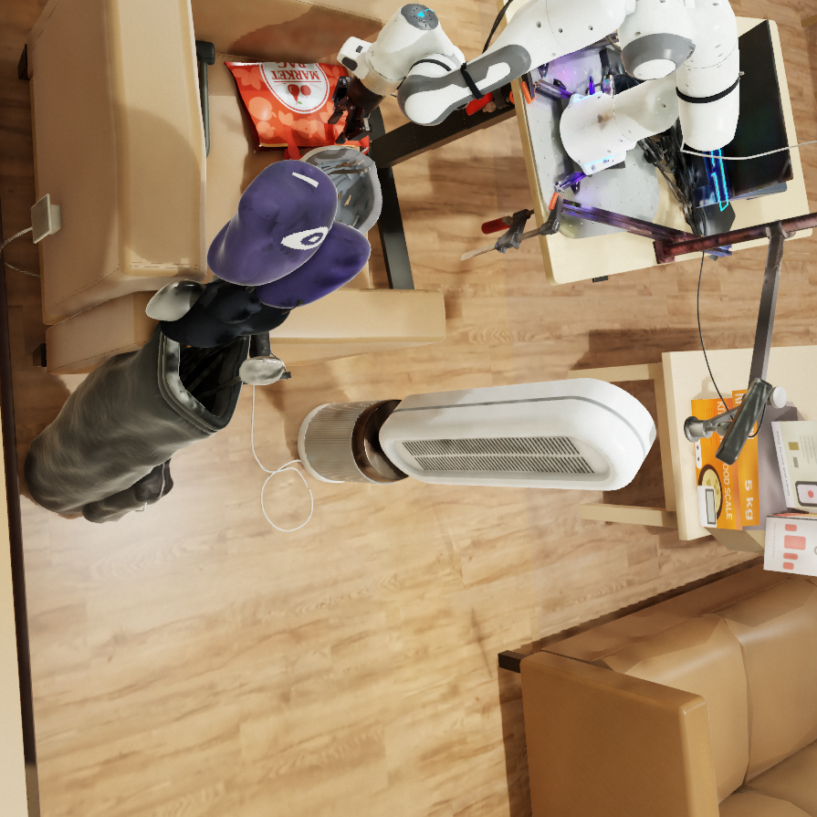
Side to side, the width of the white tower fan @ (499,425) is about 0.8 ft.
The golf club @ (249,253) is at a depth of 3.8 ft.
